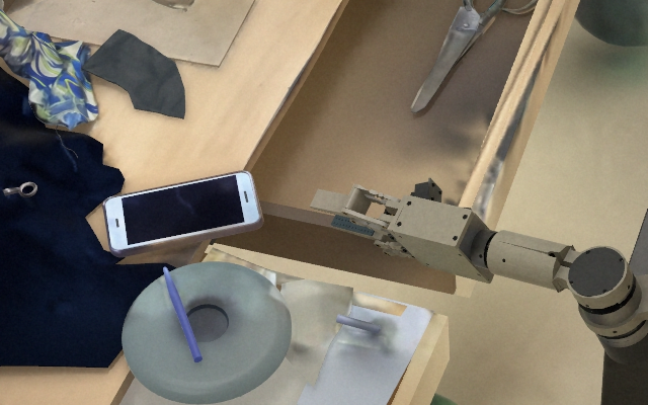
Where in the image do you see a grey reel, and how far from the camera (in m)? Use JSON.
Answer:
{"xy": [255, 343], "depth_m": 1.564}

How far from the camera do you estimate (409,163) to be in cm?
183.9

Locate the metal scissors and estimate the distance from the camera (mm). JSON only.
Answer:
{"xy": [465, 34], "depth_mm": 1959}

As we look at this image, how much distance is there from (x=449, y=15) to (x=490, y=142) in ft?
0.943

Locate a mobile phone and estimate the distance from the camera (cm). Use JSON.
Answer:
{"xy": [156, 220], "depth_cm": 167.9}

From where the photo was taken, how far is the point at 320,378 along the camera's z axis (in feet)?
5.149

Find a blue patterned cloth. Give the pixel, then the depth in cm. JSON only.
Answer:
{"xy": [20, 53], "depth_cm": 183.4}

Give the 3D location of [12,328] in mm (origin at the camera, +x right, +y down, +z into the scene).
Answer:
(-313, 127, 1596)

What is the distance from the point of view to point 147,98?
1.825m

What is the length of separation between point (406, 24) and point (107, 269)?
0.562 meters

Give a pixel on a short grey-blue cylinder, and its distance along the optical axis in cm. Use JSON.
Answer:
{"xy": [372, 328], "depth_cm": 159.5}

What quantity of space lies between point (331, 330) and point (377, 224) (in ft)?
0.428

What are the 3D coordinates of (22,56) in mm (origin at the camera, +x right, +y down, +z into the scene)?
(-348, -169, 1833)

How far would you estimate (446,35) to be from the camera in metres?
1.979

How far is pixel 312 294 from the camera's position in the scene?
163.7cm

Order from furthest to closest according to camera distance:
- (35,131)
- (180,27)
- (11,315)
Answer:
(180,27)
(35,131)
(11,315)

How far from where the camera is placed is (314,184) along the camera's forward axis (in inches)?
72.07

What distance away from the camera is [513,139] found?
177.1cm

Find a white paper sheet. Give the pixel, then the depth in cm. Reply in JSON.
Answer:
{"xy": [345, 374], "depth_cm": 157.0}

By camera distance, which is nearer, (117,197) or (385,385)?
(385,385)

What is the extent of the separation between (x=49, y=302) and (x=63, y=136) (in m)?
0.234

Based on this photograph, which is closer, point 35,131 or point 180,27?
point 35,131

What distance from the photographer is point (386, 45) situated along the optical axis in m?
1.978
